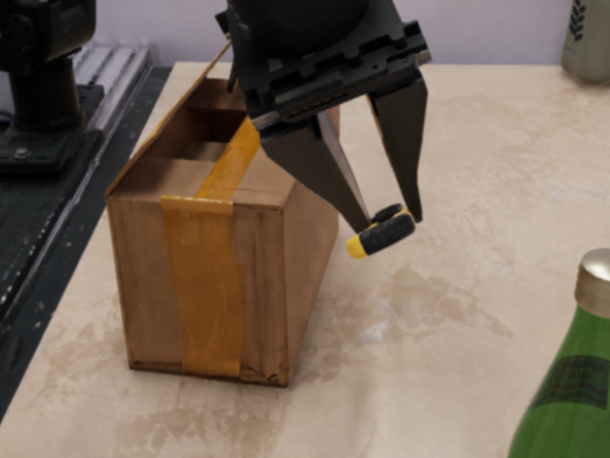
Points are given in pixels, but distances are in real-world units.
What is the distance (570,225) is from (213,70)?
0.526 metres

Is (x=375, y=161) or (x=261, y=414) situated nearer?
(x=261, y=414)

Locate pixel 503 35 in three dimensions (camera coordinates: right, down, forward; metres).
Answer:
(0.258, -0.251, 1.161)

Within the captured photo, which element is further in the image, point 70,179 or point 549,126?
point 549,126

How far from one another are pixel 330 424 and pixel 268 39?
0.279 m

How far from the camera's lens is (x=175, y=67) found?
1.138 meters

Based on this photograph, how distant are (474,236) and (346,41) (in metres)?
0.417

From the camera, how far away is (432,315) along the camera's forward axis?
670mm

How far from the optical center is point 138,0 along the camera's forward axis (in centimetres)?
115.9

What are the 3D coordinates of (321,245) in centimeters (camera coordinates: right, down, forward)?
(1.3, 1.3, 68.6)

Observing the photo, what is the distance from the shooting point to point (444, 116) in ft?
3.266

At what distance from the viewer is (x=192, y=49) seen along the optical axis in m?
1.188

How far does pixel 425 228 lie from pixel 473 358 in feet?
0.598

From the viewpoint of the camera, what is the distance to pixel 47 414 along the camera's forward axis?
583mm

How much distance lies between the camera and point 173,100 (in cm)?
104.3

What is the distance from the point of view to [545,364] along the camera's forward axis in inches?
24.32

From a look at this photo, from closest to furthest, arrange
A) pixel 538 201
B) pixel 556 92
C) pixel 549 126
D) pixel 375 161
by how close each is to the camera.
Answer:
pixel 538 201
pixel 375 161
pixel 549 126
pixel 556 92

